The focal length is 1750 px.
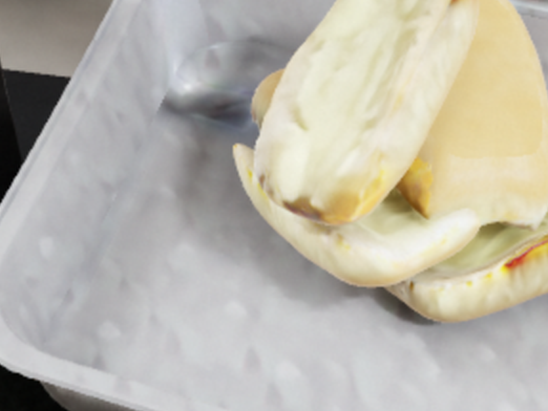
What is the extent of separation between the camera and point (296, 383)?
2.228 feet

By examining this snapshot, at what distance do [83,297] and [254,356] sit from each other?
0.259ft

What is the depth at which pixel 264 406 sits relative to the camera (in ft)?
2.21

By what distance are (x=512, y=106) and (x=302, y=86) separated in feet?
0.27

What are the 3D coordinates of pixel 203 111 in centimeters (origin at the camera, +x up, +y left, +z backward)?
(4.2, 3.2, -79.4)

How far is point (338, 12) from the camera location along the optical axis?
2.288 feet

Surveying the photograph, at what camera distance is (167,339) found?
27.53 inches

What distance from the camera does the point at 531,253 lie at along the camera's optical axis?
671 millimetres

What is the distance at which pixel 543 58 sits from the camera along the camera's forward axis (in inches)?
30.21

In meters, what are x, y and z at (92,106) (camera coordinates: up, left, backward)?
(0.042, 0.076, -0.738)

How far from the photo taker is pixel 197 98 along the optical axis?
80.1 centimetres

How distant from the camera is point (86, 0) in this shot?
8.048 ft

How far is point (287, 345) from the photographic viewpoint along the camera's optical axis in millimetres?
693

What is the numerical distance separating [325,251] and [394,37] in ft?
0.28

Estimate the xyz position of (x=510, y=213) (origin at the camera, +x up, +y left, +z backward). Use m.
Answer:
(-0.003, -0.091, -0.672)
